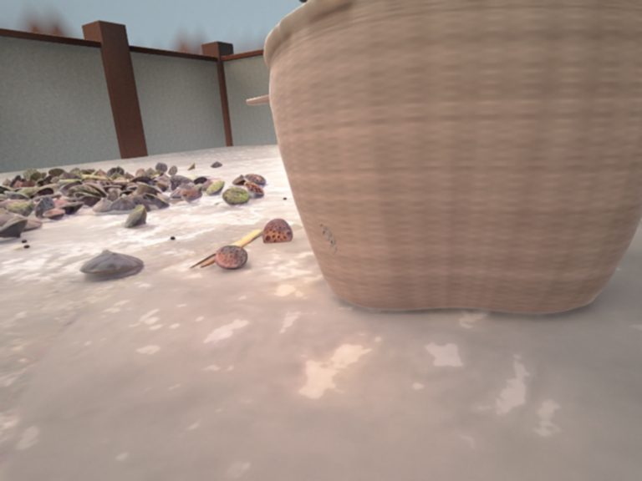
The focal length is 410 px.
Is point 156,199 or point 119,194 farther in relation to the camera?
point 119,194

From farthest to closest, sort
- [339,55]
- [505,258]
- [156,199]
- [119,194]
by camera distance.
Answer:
[119,194] → [156,199] → [505,258] → [339,55]

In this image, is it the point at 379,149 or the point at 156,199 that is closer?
the point at 379,149

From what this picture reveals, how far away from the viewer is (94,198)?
74.44 inches

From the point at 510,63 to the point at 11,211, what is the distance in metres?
1.91

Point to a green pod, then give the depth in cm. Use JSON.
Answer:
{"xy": [231, 198], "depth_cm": 169.9}

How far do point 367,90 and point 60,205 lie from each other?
5.440 feet

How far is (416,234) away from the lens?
0.59 metres

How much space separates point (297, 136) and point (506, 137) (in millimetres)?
285

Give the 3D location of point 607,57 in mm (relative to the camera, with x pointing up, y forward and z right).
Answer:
(207, 467, 322)

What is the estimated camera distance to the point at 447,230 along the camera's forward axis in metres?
0.58

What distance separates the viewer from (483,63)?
1.558ft

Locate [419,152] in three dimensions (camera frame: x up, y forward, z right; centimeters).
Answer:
(11.3, 53.2, 12.6)

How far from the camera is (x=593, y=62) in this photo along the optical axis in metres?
0.47

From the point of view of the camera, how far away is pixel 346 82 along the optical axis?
21.05 inches

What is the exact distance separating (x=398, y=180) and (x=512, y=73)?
0.591 ft

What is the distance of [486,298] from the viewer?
0.64 m

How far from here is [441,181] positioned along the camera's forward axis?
545 millimetres
